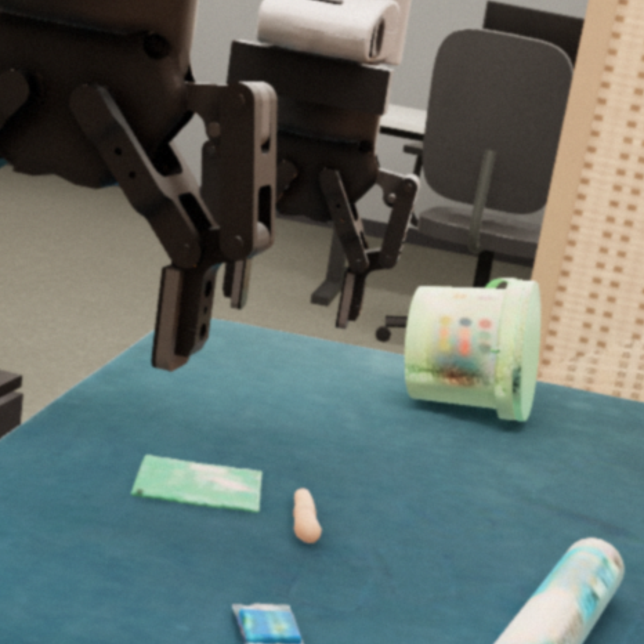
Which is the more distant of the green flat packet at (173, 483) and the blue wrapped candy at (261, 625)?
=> the green flat packet
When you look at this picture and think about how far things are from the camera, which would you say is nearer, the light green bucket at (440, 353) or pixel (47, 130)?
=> pixel (47, 130)
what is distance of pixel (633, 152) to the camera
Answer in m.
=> 1.514 meters
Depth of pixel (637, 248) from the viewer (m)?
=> 1.533 meters
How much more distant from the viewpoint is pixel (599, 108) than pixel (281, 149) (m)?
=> 0.698 meters
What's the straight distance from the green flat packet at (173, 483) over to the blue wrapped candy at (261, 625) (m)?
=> 0.247 meters
